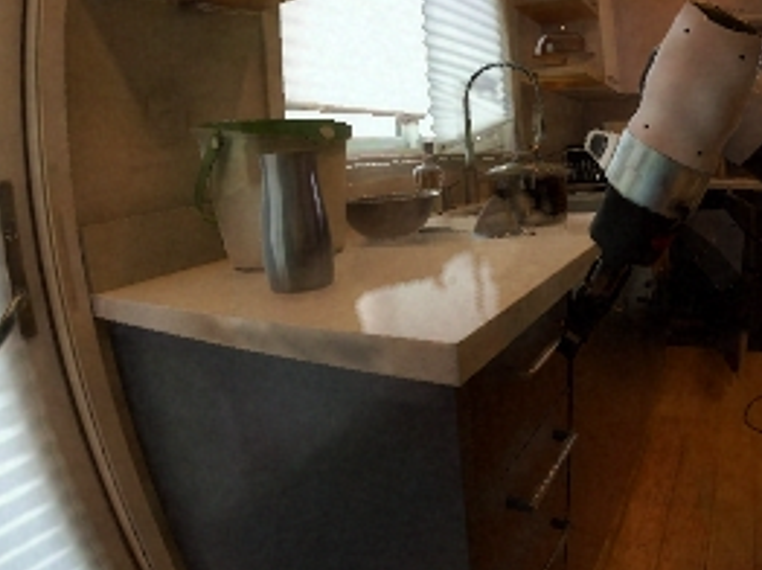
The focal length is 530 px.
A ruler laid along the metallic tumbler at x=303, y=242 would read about 15.9 centimetres.
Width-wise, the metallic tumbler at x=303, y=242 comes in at 7.6 centimetres.
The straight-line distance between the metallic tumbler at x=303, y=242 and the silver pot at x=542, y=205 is 53.3 centimetres.
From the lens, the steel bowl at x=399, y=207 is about 92.3 centimetres away.
